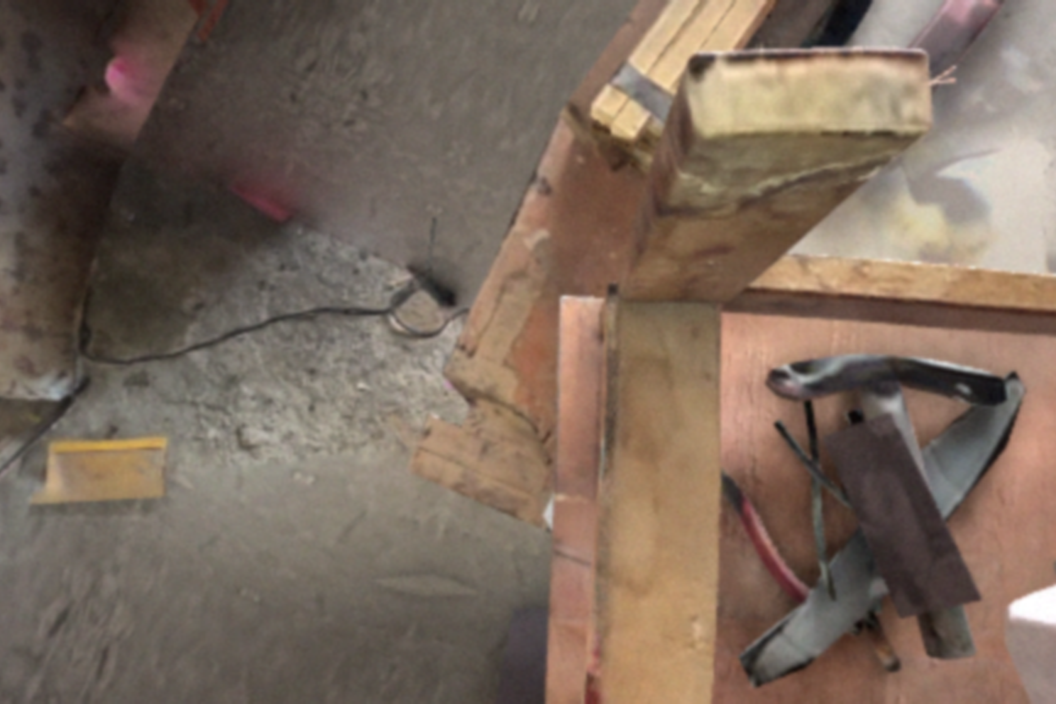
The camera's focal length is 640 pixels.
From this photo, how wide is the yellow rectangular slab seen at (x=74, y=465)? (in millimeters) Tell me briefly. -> The yellow rectangular slab seen at (x=74, y=465): about 113 mm.
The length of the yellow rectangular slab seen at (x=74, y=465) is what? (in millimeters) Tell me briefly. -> around 240 mm
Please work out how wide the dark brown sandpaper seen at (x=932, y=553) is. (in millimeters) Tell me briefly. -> roughly 38 mm
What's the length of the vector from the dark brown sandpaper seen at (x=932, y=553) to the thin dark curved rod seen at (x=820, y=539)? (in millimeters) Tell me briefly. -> 52 mm
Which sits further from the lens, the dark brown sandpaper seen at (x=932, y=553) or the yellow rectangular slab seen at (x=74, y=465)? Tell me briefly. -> I'd go with the yellow rectangular slab.
